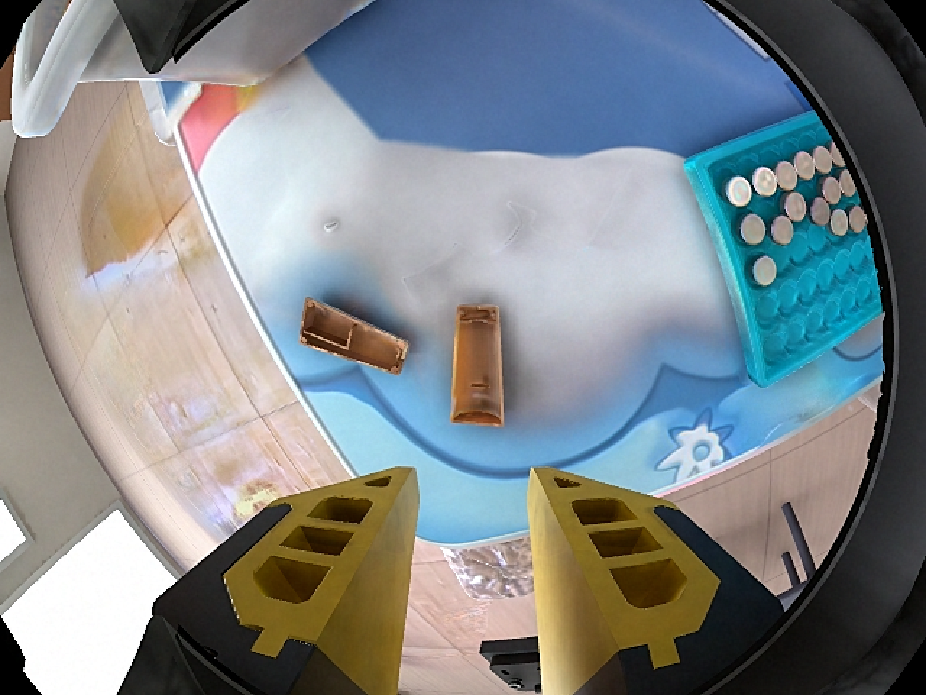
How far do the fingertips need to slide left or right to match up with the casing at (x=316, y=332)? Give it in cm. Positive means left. 6.9
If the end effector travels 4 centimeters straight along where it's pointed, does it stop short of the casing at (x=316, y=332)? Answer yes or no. Yes
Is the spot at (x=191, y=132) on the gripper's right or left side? left
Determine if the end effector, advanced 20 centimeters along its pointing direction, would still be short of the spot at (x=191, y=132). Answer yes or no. No
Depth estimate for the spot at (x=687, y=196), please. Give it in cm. 11.3
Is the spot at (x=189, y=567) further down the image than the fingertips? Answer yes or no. Yes
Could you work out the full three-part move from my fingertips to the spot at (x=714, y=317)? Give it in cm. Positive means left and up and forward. [-9.4, 2.9, 5.1]
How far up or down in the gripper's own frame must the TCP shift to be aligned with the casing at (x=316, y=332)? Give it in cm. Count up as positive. 1.2
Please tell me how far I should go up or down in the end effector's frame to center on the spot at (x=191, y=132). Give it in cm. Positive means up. 11.5
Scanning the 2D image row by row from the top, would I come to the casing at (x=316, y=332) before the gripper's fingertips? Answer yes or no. Yes
